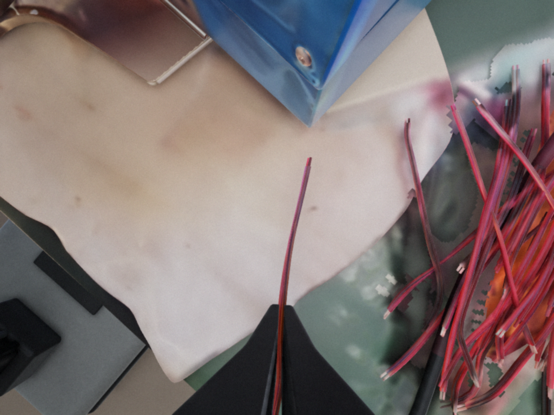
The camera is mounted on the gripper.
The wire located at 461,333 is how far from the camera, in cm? 14 cm
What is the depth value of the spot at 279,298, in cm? 11 cm
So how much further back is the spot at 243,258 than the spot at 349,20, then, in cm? 9 cm
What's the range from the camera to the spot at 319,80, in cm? 9 cm
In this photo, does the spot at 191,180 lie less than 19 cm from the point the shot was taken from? yes
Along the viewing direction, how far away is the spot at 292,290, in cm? 15 cm
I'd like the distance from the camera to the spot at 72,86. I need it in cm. 16 cm
